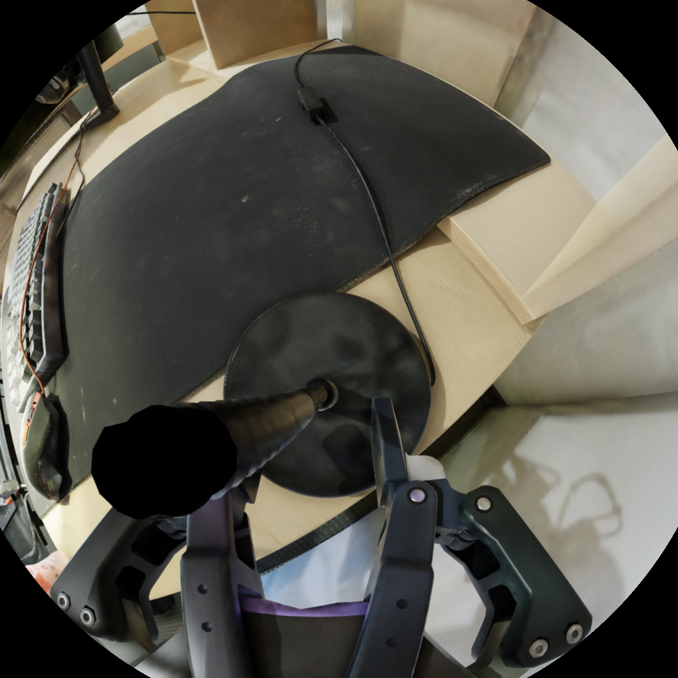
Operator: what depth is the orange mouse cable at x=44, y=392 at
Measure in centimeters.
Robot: 14.8 cm
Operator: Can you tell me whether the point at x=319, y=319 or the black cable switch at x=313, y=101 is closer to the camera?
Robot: the point at x=319, y=319
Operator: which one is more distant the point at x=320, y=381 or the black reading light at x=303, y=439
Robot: the black reading light at x=303, y=439
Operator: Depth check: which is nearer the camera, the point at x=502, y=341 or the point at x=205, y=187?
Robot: the point at x=502, y=341
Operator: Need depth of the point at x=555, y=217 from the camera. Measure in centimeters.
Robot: 17.8 cm
